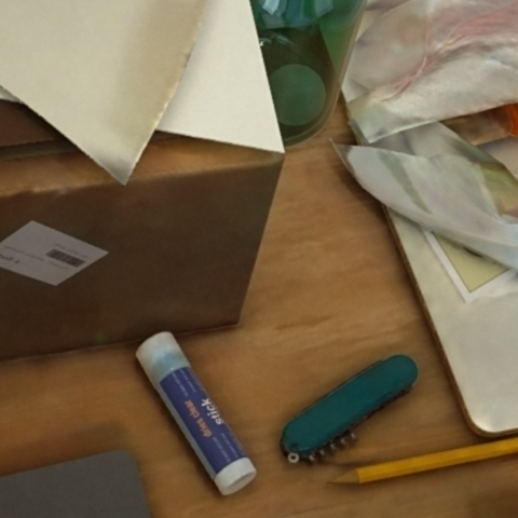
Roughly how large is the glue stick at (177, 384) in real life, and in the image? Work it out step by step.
Physical size: about 6.4 cm
Endpoints: (149, 337), (208, 434)
Apparent size = sqrt((208 - 149)^2 + (434 - 337)^2) = 114 px
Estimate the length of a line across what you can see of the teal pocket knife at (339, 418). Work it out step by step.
Physical size: about 9.2 cm
Endpoints: (284, 456), (417, 366)
Apparent size = sqrt((417 - 284)^2 + (456 - 366)^2) = 161 px
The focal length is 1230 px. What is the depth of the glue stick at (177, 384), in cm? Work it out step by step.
Distance = focal length * physical size / apparent size = 1230 * 6.4 / 114 = 69.1 cm
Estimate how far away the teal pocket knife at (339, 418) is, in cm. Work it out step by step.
Distance = focal length * physical size / apparent size = 1230 * 9.2 / 161 = 70.3 cm
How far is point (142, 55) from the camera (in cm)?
58.8
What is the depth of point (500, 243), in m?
0.731
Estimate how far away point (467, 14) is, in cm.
80.0
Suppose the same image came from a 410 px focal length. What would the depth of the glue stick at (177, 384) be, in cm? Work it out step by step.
Distance = focal length * physical size / apparent size = 410 * 6.4 / 114 = 23.0 cm
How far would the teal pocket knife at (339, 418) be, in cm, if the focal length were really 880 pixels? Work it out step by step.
Distance = focal length * physical size / apparent size = 880 * 9.2 / 161 = 50.3 cm
